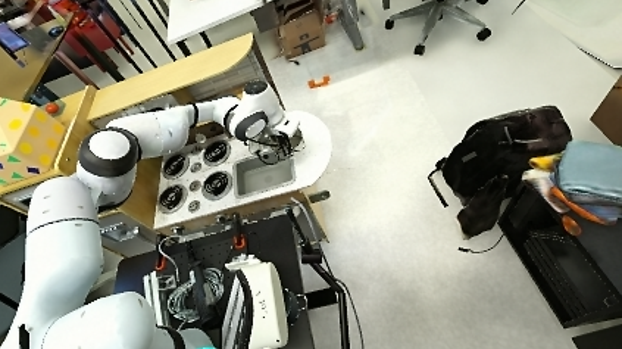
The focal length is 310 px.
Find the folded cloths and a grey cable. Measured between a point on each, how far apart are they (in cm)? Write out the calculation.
Folded cloths: pixel (609, 168), depth ≈ 89.1 cm
Grey cable: pixel (188, 314), depth ≈ 82.8 cm
Difference across the image ≈ 123.5 cm
Depth difference = 89.1 − 82.8 = 6.3 cm
Straight-line distance = √(difference across the image² + depth difference²) = √(123.5² + 6.3²) = 123.7 cm
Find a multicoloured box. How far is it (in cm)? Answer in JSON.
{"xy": [12, 131], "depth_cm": 87.3}
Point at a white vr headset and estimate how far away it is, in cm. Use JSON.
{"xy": [261, 296], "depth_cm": 67.6}
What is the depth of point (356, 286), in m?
1.424
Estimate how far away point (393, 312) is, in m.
1.322
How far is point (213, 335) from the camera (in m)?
0.750
